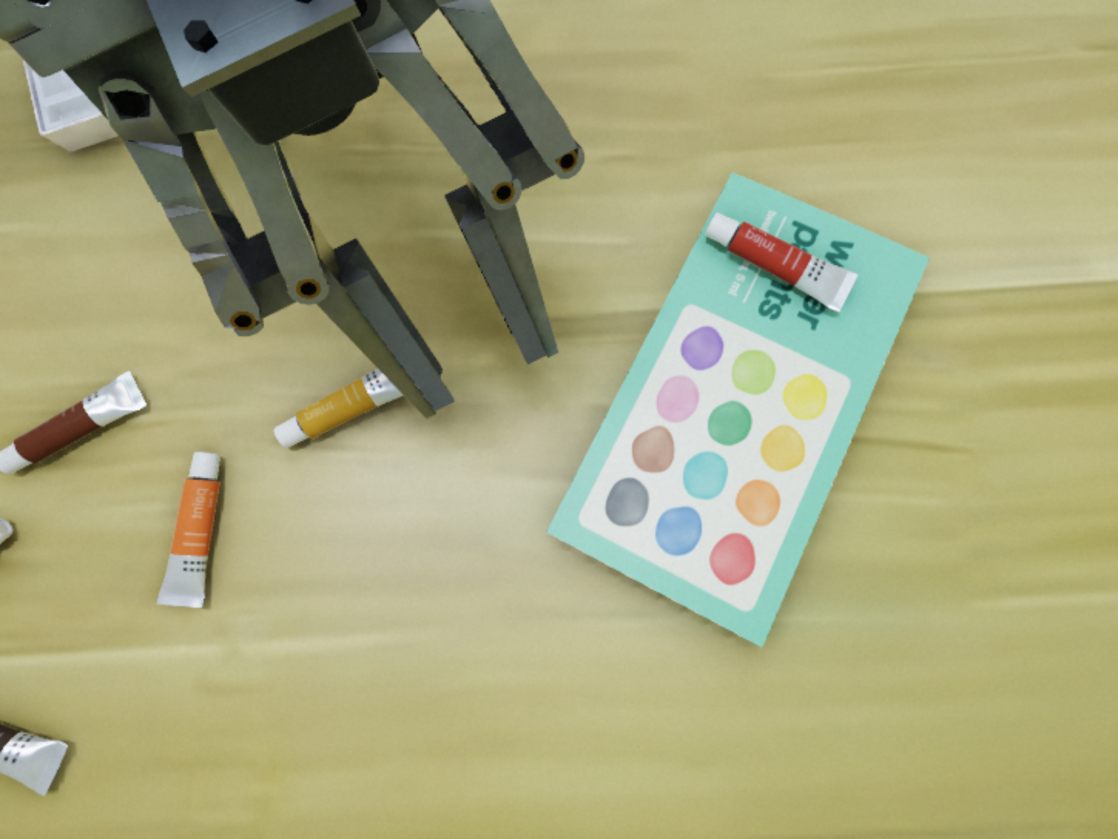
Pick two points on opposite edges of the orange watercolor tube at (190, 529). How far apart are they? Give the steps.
Physical span ≈ 5.4 cm
Opposite edges: (179, 606), (198, 476)
Span in the image = √((198 - 179)² + (606 - 476)²) = 131 px
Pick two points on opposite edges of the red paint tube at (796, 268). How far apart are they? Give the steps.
Physical span ≈ 5.3 cm
Opposite edges: (732, 236), (847, 293)
Span in the image = √((847 - 732)² + (293 - 236)²) = 128 px
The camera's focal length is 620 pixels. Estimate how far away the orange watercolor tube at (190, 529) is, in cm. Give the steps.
Depth = focal length · physical span / span in the image = 620 · 5.4 / 131 = 25.6 cm
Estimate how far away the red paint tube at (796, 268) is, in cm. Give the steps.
Depth = focal length · physical span / span in the image = 620 · 5.3 / 128 = 25.7 cm
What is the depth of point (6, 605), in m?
0.268
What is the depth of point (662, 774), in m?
0.245
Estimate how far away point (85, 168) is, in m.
0.314
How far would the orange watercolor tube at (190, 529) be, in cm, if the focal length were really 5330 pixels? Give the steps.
Depth = focal length · physical span / span in the image = 5330 · 5.4 / 131 = 219.7 cm
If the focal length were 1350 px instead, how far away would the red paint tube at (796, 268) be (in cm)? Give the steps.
Depth = focal length · physical span / span in the image = 1350 · 5.3 / 128 = 55.9 cm
